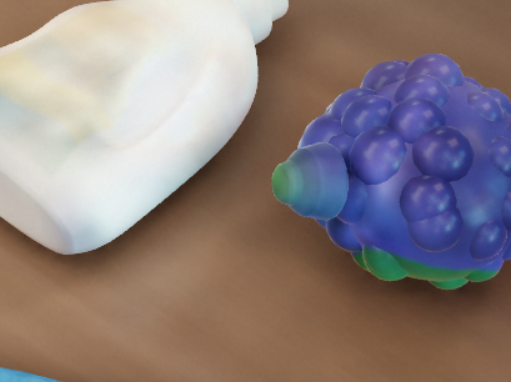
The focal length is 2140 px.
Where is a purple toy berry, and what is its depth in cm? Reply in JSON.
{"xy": [451, 191], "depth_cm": 46.2}
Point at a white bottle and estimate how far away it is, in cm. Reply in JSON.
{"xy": [76, 104], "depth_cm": 50.3}
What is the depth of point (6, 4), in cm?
56.8
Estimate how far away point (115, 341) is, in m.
0.48
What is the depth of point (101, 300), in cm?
49.0
